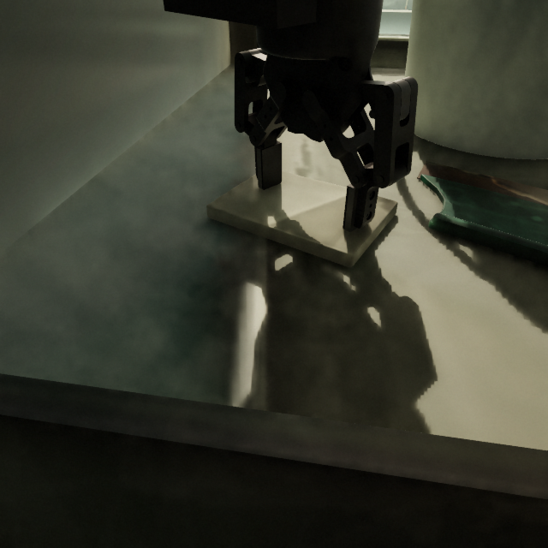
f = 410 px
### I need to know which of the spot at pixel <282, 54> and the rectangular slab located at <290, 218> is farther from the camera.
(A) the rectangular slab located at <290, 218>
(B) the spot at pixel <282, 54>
A

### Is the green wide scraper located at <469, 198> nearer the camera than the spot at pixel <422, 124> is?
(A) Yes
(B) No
A

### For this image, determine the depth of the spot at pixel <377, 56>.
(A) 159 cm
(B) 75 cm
B

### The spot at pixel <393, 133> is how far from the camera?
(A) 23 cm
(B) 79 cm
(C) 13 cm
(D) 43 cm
A

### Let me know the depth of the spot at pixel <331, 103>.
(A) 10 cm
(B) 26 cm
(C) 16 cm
B

